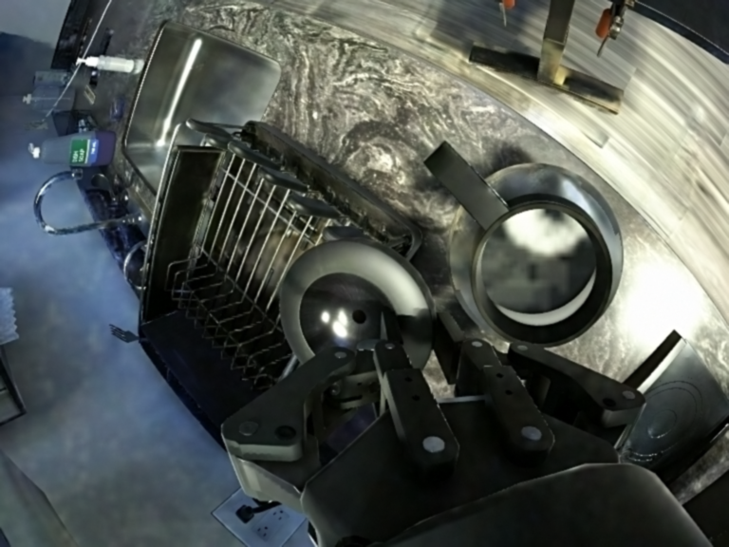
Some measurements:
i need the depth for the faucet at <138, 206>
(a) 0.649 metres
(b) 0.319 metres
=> a
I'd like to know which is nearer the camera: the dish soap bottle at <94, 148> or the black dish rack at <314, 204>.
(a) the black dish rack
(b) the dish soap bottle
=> a
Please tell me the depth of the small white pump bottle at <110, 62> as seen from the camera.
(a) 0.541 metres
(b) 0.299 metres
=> a
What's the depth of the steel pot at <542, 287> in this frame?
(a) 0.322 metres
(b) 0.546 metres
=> a
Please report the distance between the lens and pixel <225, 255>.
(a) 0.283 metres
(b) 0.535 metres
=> b
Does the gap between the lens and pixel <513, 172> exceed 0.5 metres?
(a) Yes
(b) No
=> b
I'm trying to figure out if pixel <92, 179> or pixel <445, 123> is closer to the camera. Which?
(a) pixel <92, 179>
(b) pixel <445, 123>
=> b
